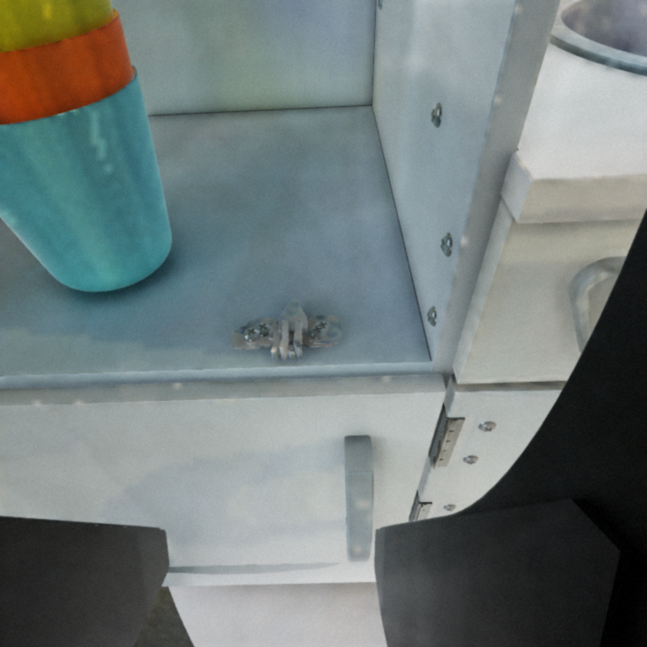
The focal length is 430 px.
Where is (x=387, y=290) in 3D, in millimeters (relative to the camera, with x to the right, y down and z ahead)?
(30, -16, 200)

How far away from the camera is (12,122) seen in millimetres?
138

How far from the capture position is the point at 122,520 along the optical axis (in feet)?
0.861

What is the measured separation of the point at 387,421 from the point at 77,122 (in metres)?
0.161

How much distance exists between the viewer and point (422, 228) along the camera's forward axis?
179 millimetres

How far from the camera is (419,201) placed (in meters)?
0.184

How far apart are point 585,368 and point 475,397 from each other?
15.3 cm

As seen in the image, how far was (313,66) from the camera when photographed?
33.6 cm

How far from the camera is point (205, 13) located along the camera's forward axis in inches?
12.21

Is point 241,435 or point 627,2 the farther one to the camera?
point 627,2

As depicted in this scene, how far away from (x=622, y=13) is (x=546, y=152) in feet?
0.648

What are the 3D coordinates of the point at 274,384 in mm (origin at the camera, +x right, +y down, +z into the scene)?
(-20, 25, 172)

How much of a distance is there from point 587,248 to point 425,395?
0.253ft

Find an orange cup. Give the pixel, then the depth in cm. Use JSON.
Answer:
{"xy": [40, 75], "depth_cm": 13.2}

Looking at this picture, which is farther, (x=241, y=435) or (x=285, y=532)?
(x=285, y=532)

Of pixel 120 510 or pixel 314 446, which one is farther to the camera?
pixel 120 510

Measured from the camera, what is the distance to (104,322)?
193 millimetres

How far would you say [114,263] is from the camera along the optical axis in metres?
0.190
